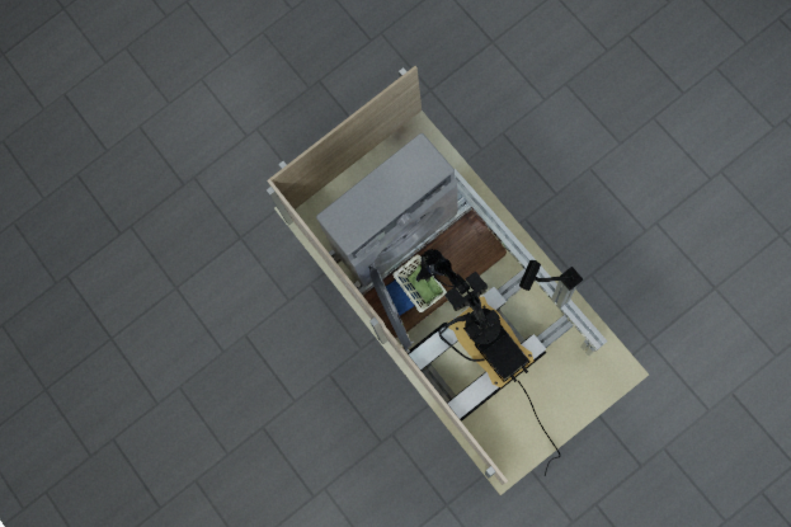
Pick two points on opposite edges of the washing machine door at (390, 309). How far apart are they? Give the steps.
Actual size ≈ 23.1 cm
Endpoints: (371, 270), (409, 346)
Size in pixels = sqrt((409 - 371)^2 + (346 - 270)^2) = 85 px
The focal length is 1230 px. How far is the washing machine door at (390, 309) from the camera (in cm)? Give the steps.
Distance = focal length * actual size / size in pixels = 1230 * 23.1 / 85 = 334.3 cm
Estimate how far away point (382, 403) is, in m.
4.409
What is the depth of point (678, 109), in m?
4.561
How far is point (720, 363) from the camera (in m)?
4.298
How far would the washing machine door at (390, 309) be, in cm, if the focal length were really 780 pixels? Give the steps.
Distance = focal length * actual size / size in pixels = 780 * 23.1 / 85 = 212.0 cm
